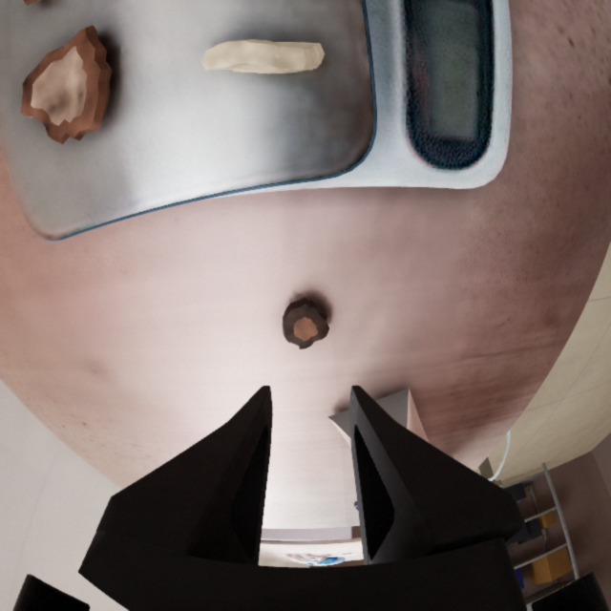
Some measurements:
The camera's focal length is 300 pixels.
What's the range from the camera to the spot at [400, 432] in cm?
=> 7.0 centimetres.
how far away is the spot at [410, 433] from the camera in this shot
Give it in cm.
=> 6.9 centimetres.
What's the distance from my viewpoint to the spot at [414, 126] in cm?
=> 7.7 centimetres.
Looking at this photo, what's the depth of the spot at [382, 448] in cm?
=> 6.5 centimetres.
